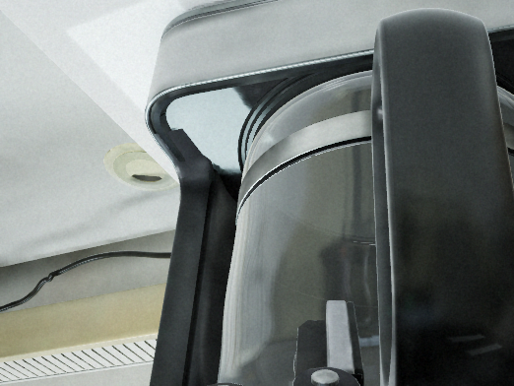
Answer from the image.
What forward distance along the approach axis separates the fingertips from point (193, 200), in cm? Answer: 14cm
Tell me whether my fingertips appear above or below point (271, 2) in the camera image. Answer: below
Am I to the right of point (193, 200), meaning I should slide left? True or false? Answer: true
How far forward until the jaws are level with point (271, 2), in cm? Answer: 14cm
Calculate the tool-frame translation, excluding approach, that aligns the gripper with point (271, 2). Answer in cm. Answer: left by 5cm, up by 9cm
